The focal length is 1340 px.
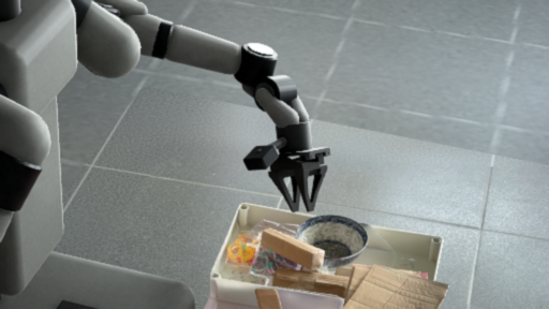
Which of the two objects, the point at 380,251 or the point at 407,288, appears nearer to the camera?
the point at 407,288

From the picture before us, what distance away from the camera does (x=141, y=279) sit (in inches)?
85.52

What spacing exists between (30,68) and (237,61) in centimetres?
57.8

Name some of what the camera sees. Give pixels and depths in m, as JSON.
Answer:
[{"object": "flat brown cardboard sheet", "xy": [358, 273], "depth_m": 2.025}, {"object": "brown cardboard block", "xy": [291, 251], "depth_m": 2.135}]

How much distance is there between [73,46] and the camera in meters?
1.81

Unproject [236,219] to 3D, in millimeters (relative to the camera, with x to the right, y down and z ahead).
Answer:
(-64, 109, 2237)

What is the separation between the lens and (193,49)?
7.198 ft

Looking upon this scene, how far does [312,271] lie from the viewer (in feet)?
7.18

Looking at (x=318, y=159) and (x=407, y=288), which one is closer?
(x=407, y=288)

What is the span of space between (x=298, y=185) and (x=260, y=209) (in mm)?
119

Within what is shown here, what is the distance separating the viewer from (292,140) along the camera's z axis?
2.17m

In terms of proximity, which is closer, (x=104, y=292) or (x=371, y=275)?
(x=371, y=275)

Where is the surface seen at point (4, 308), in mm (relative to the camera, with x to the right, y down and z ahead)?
(-424, 242, 2098)

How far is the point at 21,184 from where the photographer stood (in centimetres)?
157.4

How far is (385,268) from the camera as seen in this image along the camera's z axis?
202.5 centimetres

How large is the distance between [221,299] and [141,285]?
0.14 m

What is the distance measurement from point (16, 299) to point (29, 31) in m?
0.58

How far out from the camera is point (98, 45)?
188.4cm
